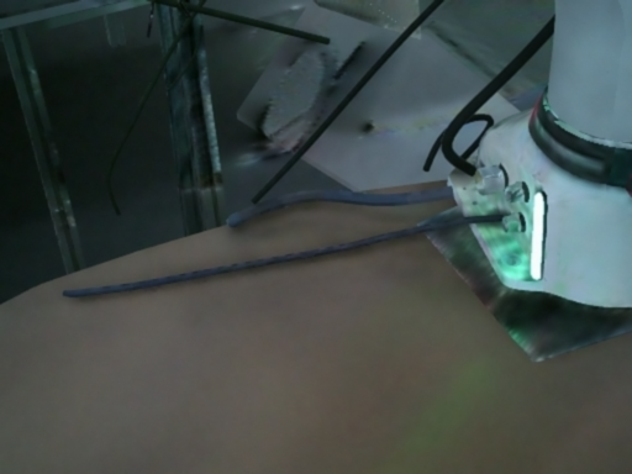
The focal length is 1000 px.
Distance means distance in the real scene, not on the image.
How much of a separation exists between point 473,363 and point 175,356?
0.22m

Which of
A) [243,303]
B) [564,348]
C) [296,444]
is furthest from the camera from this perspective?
[243,303]

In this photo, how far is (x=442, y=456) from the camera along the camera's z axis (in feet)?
2.18

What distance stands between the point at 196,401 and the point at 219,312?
9.1 cm

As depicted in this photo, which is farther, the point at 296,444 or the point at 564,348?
the point at 564,348

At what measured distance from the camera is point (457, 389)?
70.9 cm

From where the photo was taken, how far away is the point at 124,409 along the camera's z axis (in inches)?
27.93

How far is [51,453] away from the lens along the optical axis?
0.68 metres

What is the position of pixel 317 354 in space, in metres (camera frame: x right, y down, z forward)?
(0.001, 0.088, 0.742)

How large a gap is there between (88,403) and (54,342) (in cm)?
7.2

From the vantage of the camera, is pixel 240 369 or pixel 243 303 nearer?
pixel 240 369

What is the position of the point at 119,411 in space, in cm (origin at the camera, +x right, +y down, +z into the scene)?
(-14.0, 12.4, 70.8)

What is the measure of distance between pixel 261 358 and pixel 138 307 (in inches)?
4.57

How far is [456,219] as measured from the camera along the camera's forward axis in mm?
854

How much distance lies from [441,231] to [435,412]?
0.20 m

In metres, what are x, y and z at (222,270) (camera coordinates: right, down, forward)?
(-0.076, 0.028, 0.813)

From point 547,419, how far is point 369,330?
0.491 ft

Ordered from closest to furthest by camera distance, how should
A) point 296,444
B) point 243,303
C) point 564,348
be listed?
point 296,444 → point 564,348 → point 243,303

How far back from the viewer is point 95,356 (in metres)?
0.75

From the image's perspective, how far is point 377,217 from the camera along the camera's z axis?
86.5 cm

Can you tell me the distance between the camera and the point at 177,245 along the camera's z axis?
33.42 inches

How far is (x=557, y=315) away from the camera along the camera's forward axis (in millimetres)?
758

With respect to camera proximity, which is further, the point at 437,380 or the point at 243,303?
the point at 243,303
